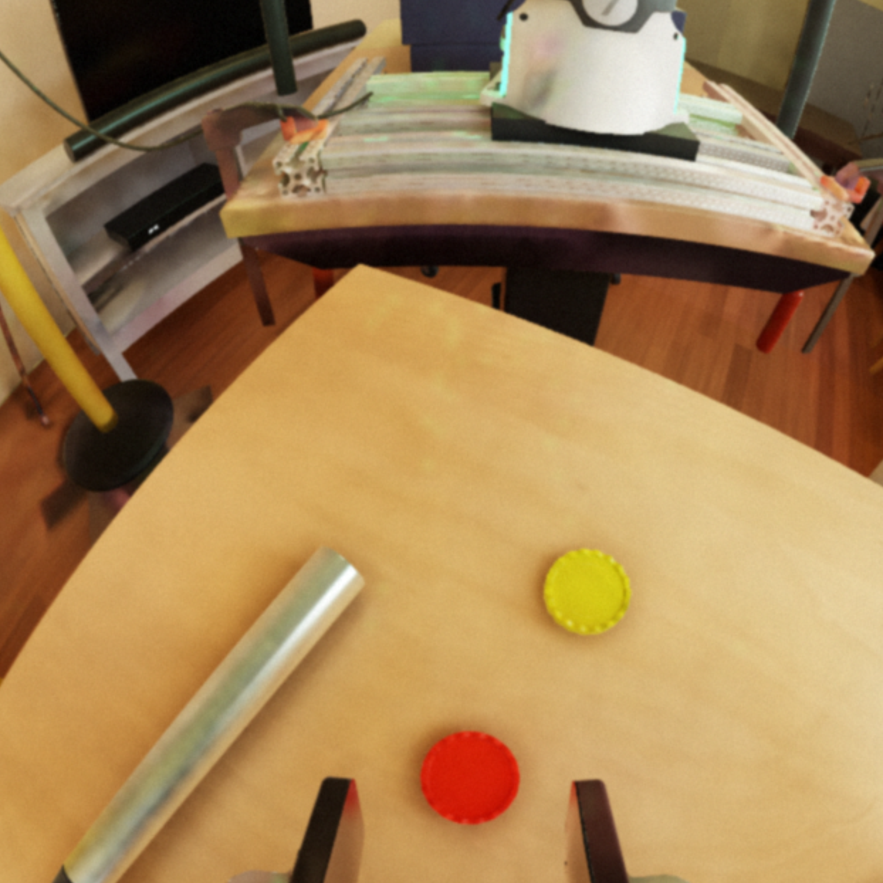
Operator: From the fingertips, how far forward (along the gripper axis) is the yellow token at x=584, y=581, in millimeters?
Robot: about 89 mm
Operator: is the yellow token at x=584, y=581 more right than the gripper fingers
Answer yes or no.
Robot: yes
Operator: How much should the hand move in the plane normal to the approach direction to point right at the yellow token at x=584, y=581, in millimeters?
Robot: 42 mm to the right / 17 mm up
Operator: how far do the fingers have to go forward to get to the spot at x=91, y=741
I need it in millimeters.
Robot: about 36 mm
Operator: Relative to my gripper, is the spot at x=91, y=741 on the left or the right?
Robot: left
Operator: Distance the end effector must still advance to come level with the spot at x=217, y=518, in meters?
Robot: about 0.107 m
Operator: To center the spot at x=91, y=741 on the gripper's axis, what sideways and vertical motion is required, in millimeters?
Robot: 148 mm to the left / 40 mm down
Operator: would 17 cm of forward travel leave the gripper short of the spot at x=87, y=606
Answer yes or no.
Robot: no
